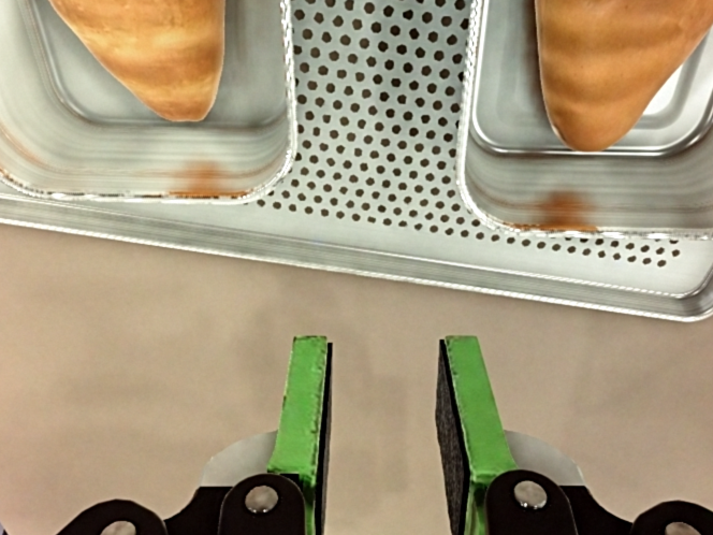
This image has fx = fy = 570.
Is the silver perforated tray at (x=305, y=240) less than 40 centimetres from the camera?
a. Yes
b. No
a
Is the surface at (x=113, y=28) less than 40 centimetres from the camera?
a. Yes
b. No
a
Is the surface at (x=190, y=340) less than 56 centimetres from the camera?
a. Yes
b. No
a
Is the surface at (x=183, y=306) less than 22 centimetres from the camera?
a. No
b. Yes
a
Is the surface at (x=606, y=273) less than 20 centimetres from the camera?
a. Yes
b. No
b
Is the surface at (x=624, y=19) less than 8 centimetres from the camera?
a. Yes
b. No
b
